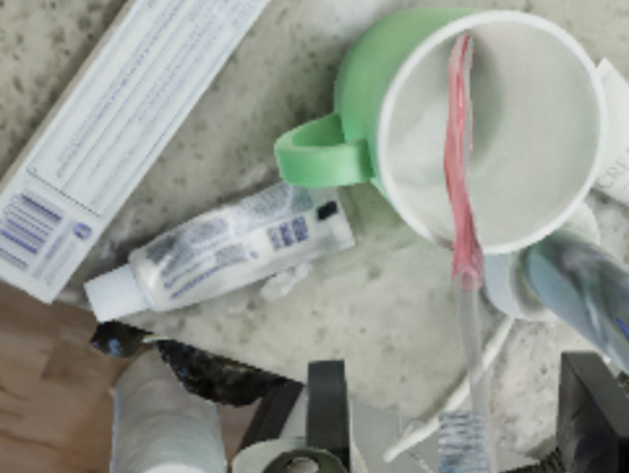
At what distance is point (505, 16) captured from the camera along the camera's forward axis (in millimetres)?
257

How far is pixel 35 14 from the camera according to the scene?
315mm

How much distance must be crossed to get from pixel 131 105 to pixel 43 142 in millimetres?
31

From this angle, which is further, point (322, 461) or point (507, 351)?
point (507, 351)

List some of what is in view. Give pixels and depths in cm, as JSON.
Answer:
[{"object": "toothbrush", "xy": [463, 448], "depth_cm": 21.5}, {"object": "white toothpaste box", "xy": [69, 215], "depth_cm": 30.7}]

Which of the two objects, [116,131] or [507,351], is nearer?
[116,131]

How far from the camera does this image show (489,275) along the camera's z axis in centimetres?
36.4

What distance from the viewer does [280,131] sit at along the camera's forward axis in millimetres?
342

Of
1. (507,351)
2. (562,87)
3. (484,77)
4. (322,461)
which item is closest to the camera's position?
(322,461)

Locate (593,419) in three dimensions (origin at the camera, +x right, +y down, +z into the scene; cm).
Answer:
(4.8, 3.2, 14.7)

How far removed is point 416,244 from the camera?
1.202 ft

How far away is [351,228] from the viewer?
0.36 m

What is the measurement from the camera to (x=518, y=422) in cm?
40.2

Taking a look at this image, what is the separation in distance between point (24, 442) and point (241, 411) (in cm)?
30.6

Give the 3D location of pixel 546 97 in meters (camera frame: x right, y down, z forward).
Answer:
(0.082, -0.049, 0.305)

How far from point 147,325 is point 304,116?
0.341 ft

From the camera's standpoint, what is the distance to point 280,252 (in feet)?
1.14

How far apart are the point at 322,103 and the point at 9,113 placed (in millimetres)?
113
